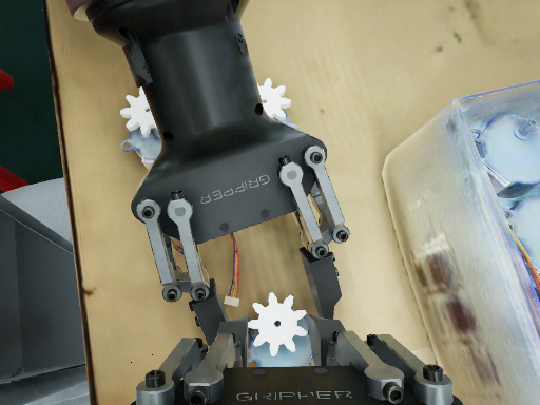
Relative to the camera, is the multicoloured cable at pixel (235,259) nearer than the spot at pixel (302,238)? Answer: No
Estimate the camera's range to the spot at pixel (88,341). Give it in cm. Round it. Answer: That's 25 centimetres.
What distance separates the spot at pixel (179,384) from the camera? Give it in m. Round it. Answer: Around 0.13 metres.
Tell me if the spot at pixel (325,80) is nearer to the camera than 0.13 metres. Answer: No
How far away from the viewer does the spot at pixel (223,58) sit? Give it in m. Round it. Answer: That's 0.16 metres.
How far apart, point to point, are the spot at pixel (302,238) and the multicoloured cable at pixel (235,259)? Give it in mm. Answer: That's roughly 54 millimetres.
